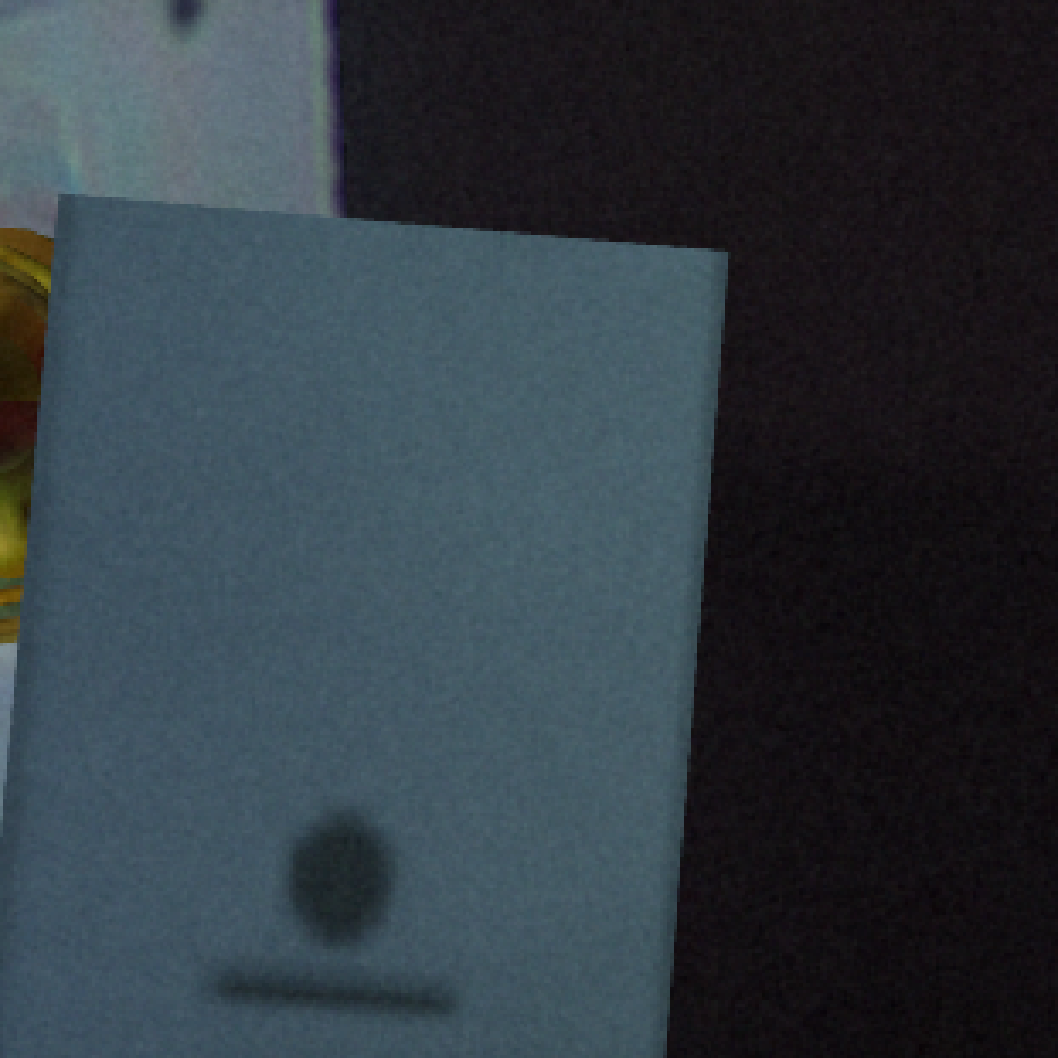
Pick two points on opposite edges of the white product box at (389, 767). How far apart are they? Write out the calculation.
Physical size ≈ 3.4 cm
Edges: (10, 736), (687, 793)
Size in the image = √((687 - 10)² + (793 - 736)²) = 679 px
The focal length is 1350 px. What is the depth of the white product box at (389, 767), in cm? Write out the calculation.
Depth = focal length · physical size / size in the image = 1350 · 3.4 / 679 = 6.8 cm
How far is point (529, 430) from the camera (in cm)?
6.7
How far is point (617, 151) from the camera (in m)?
0.19
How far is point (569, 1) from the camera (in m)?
0.19
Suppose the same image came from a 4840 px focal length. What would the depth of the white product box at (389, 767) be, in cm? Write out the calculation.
Depth = focal length · physical size / size in the image = 4840 · 3.4 / 679 = 24.2 cm
